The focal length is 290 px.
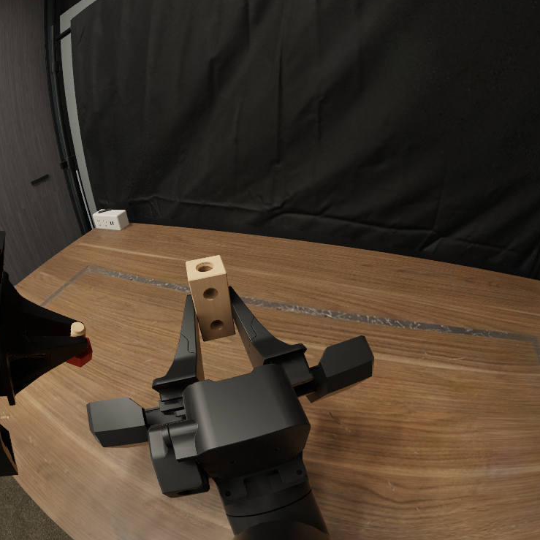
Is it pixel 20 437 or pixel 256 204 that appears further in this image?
pixel 256 204

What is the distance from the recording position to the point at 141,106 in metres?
0.680

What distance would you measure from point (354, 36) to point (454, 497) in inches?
30.46

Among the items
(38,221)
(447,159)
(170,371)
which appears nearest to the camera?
(170,371)

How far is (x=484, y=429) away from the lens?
263mm

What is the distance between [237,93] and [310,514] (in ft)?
2.421

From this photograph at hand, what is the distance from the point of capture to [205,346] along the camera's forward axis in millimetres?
429

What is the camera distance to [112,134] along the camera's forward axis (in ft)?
2.468

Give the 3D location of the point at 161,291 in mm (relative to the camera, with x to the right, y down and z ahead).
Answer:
(-220, 44, 550)

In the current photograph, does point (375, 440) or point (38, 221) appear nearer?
point (375, 440)

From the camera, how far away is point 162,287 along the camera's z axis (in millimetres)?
562

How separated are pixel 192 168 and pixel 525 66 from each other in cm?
88.0

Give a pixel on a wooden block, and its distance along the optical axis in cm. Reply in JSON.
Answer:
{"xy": [219, 316], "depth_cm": 20.8}

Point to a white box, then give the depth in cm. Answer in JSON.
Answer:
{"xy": [104, 218], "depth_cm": 81.0}

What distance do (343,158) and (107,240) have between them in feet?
2.283

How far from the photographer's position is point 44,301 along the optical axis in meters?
0.529

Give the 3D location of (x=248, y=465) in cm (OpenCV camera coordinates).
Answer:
(-1.1, 9.1, 11.2)

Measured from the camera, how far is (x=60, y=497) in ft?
0.668

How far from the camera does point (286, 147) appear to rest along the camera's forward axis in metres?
0.637
